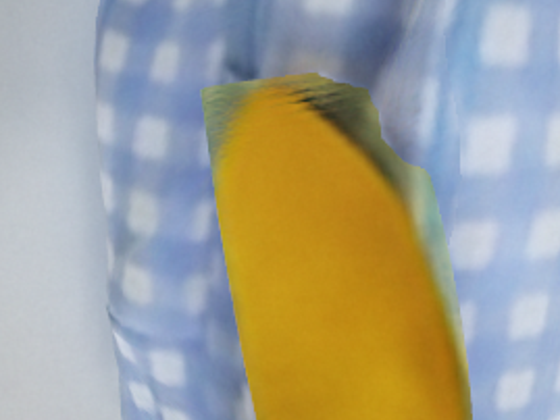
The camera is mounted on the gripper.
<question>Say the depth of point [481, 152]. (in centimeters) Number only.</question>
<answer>10</answer>
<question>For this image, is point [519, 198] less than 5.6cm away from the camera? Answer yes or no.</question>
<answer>No.</answer>
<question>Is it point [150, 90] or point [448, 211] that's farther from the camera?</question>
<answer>point [150, 90]</answer>
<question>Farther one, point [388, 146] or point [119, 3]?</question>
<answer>point [119, 3]</answer>
